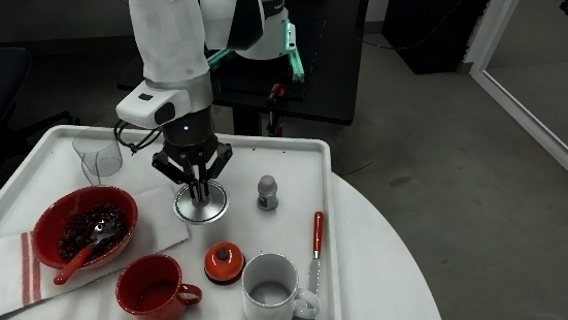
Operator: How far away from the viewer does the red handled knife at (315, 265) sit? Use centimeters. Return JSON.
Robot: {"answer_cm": 62.3}
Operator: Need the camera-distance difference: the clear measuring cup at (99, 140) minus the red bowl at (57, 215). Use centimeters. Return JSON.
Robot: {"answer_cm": 13.1}
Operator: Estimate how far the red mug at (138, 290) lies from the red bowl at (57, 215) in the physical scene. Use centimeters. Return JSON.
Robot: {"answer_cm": 21.0}
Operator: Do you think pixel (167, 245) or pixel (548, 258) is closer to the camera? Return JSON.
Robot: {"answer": "pixel (167, 245)"}
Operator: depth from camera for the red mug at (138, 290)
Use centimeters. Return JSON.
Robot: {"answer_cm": 57.0}
